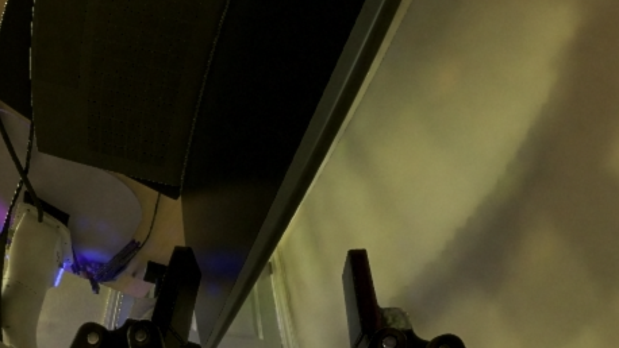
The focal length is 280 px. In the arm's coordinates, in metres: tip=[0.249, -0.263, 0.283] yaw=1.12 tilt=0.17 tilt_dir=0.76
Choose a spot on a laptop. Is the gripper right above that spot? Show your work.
Laptop: at (260, 138)
Going straight down, the gripper lands at: (248, 77)
Gap right in the image: about 0.001 m
Gap up in the image: about 0.042 m, ignoring height (the point only appears below the landing spot because of the viewpoint)
Image right, in the arm's axes = (cos(yaw), sin(yaw)) = (cos(1.12), sin(1.12)) = (0.436, 0.900)
Image up, in the arm's axes = (-sin(yaw), cos(yaw)) = (-0.900, 0.436)
Move = gap right * image right + gap up * image up = 0.001 * (0.436, 0.900) + 0.042 * (-0.900, 0.436) = (-0.037, 0.019) m
New position = tip + move = (0.249, -0.263) + (-0.037, 0.019) = (0.212, -0.244) m
Distance to move = sqrt((-0.037)^2 + 0.019^2) = 0.042 m
Lined up (within 0.02 m)? 0.042 >= 0.02, so no
